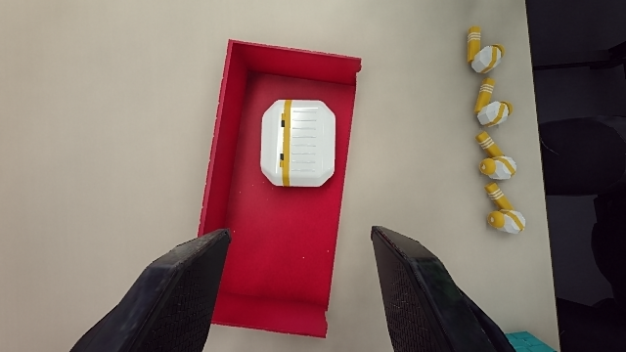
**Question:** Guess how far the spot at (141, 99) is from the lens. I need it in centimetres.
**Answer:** Around 15.7 cm.

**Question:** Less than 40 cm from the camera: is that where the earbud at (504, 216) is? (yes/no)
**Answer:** Yes.

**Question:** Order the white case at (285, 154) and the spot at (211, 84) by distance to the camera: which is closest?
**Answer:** The white case at (285, 154).

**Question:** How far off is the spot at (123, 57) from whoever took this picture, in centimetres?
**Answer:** Around 15.9 cm.

